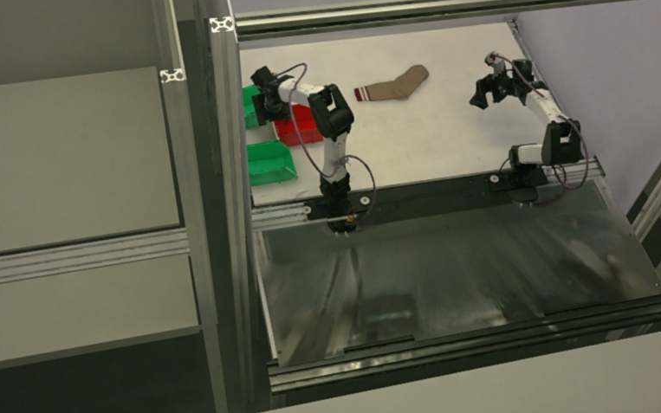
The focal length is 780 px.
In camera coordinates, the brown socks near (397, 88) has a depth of 2.8 m.
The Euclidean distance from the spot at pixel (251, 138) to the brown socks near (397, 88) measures 0.6 m.
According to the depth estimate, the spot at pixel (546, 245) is 2.4 m from the camera.
